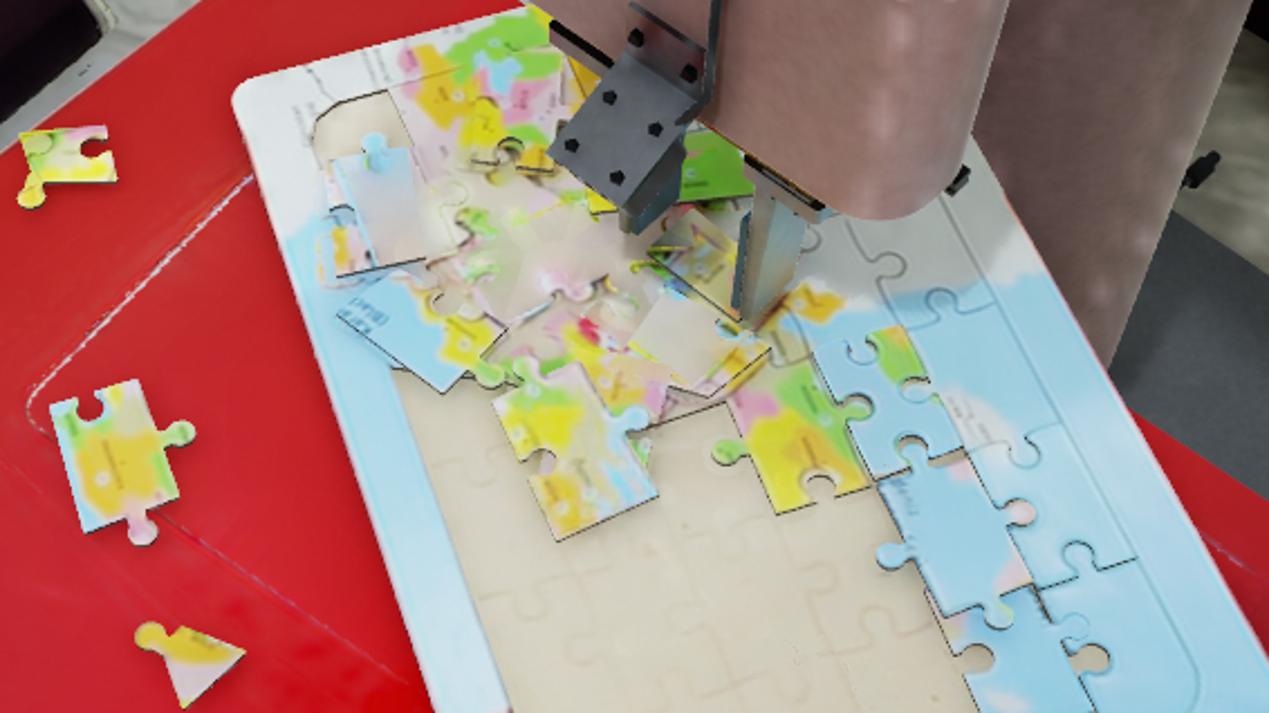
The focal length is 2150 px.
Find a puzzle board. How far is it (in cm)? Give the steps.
Position in the image: (707, 671)
Edges: (381, 554), (1077, 321)
Apparent span = √((1077 - 381)² + (554 - 321)²) = 734 px
Physical span ≈ 22.3 cm
Depth = focal length × physical span / apparent span = 2150 × 22.3 / 734 = 65.3 cm
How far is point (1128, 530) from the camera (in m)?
0.615
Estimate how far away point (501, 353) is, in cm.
64.9
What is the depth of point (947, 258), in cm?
66.6
